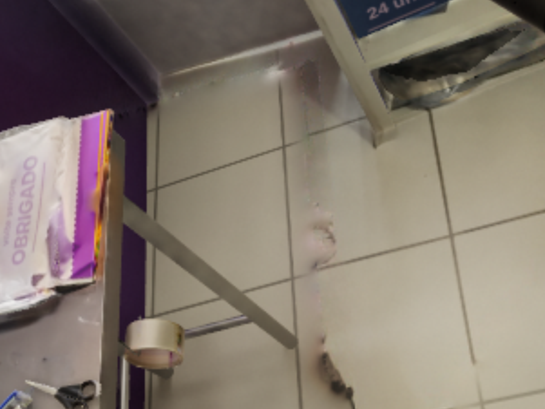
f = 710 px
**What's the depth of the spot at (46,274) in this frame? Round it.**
~103 cm

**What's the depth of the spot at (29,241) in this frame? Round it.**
~108 cm

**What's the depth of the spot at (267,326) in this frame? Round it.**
~165 cm

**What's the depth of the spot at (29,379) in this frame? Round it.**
~98 cm

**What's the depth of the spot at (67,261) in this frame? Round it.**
~104 cm

